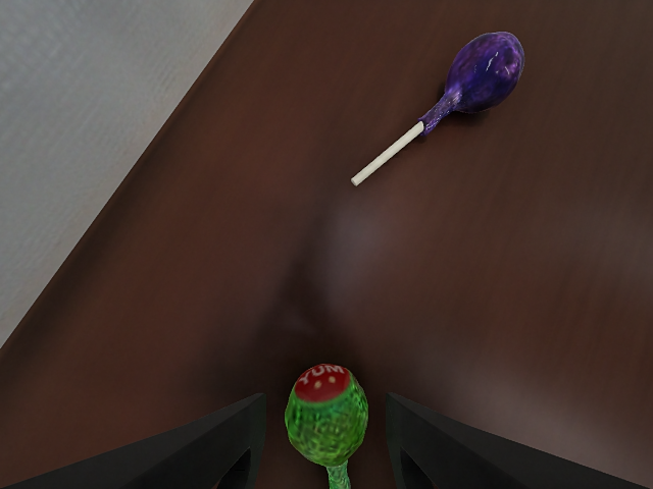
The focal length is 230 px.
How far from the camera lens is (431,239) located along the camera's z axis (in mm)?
95

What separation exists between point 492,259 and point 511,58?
72mm

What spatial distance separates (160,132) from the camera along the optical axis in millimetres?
101

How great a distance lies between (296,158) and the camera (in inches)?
3.92

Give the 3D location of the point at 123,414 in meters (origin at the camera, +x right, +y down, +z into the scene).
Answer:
(-0.075, 0.063, 0.084)

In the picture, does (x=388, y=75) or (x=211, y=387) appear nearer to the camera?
(x=211, y=387)

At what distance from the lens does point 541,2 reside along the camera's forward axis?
0.371 ft

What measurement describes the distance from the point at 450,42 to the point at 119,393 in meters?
0.206

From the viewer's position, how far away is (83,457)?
8.2cm

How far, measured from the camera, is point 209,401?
0.279ft

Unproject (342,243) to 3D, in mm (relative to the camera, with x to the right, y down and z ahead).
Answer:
(7, 0, 94)

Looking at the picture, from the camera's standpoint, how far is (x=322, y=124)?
10.2 cm

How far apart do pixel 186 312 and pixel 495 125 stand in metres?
0.155

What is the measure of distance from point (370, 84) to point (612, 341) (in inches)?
5.75

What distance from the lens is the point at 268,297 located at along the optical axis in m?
0.091

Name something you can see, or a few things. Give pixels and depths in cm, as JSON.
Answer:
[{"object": "green lollipop", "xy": [336, 412], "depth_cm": 6.3}, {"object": "purple lollipop", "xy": [472, 70], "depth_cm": 8.3}]
